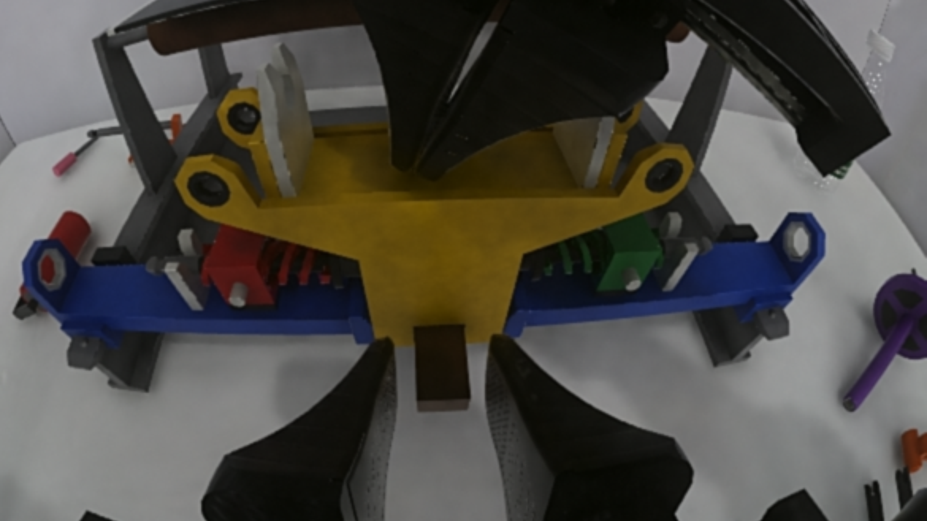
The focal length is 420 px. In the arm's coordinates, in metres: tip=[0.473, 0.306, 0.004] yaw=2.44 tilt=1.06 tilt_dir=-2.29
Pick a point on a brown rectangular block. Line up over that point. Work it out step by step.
Brown rectangular block: at (442, 369)
Going straight down, the gripper lands at: (439, 383)
Gap right in the picture ≈ 0.001 m
Gap up in the picture ≈ 0.005 m
Picture right, in the arm's axes = (cos(yaw), sin(yaw)) = (cos(2.44), sin(2.44)) = (-0.764, 0.645)
Picture up, in the arm's axes = (-sin(yaw), cos(yaw)) = (-0.645, -0.764)
Move = gap right × picture right + gap up × picture up = 0.001 × (-0.764, 0.645) + 0.005 × (-0.645, -0.764) = (-0.004, -0.003) m
New position = tip + move = (0.473, 0.306) + (-0.004, -0.003) = (0.469, 0.303) m
Length of the move = √((-0.004)² + (-0.003)²) = 0.005 m
Lined up before the move (within 0.02 m)? 0.005 < 0.02, so yes
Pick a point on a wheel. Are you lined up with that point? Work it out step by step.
Wheel: at (888, 323)
Going straight down, the gripper lands at: (439, 383)
Gap right in the picture ≈ 0.354 m
Gap up in the picture ≈ 0.013 m
Picture right, in the arm's axes = (cos(yaw), sin(yaw)) = (cos(2.44), sin(2.44)) = (-0.764, 0.645)
Picture up, in the arm's axes = (-sin(yaw), cos(yaw)) = (-0.645, -0.764)
Move = gap right × picture right + gap up × picture up = 0.354 × (-0.764, 0.645) + 0.013 × (-0.645, -0.764) = (-0.279, 0.218) m
New position = tip + move = (0.473, 0.306) + (-0.279, 0.218) = (0.194, 0.524) m
Length of the move = √((-0.279)² + 0.218²) = 0.354 m
Lined up (within 0.02 m)? 0.354 ≥ 0.02, so no
